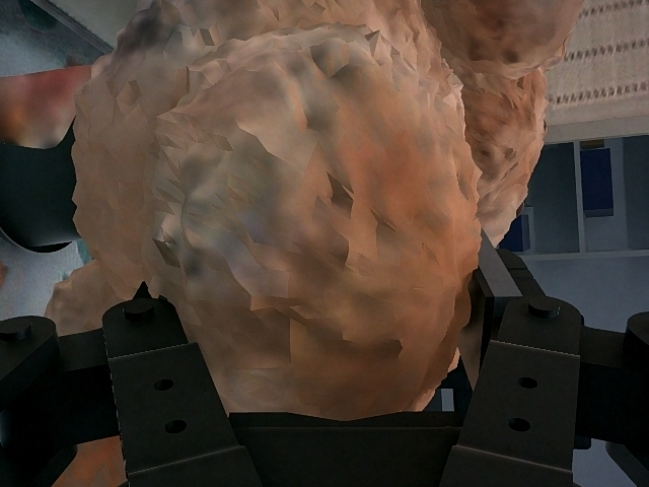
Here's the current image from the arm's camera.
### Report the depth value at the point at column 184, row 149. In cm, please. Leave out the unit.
11.6

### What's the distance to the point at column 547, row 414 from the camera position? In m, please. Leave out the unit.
0.080

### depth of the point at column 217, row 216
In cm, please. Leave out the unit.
10.6

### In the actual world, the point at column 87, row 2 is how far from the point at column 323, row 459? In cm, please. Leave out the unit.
40.2

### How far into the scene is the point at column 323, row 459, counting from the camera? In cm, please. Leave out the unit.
8.2

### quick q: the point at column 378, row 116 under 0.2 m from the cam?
Yes.

